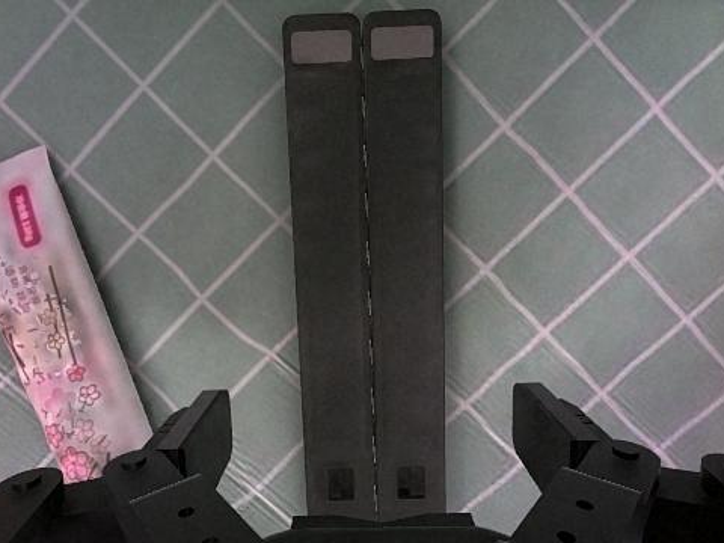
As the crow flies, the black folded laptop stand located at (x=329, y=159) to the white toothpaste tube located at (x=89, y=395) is 13.5 cm.
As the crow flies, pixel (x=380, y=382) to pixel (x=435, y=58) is 12.8 cm.
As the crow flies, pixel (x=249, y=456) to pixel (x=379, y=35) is 18.4 cm.
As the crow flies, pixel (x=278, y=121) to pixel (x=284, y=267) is 6.1 cm.
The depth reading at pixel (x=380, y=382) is 19.3 cm.
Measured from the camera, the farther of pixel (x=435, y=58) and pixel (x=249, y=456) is pixel (x=249, y=456).
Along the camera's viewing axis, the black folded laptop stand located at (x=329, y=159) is 18.1 cm out.
